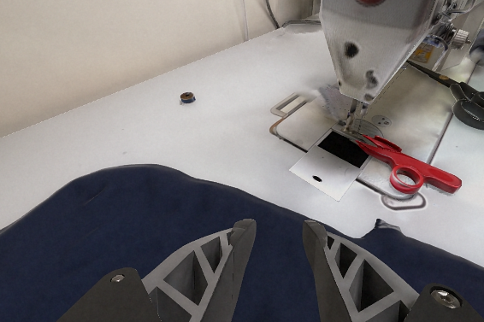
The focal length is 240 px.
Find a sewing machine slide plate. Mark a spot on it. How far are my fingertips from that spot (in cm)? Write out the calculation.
Where the fingertips would meet: pixel (279, 235), depth ≈ 11.6 cm
Sewing machine slide plate: pixel (320, 174), depth ≈ 26.1 cm
Ahead = object depth - fingertip depth = 26.1 - 11.6 = 14.5 cm
Right of the fingertips ≈ 4.6 cm
Down from the fingertips ≈ -0.7 cm
Straight-line distance = √(ahead² + right² + down²) = √(14.5² + 4.6² + (-0.7)²) = 15.2 cm
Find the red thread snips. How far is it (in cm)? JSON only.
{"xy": [390, 155], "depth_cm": 26.7}
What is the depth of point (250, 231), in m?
0.11
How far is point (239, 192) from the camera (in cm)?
23.4
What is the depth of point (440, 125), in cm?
32.5
